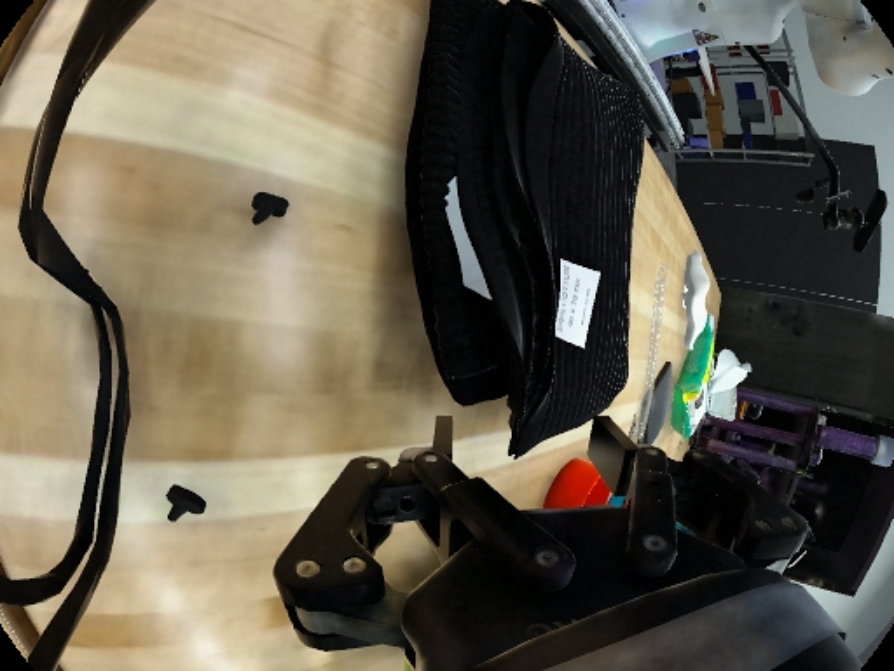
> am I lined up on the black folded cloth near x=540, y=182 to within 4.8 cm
No
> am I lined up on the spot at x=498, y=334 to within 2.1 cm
No
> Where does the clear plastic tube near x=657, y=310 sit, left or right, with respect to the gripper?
Right
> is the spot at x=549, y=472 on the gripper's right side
Yes
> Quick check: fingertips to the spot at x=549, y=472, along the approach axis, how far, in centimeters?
10.5 cm
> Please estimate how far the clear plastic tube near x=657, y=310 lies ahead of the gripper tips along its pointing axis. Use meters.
0.249 m
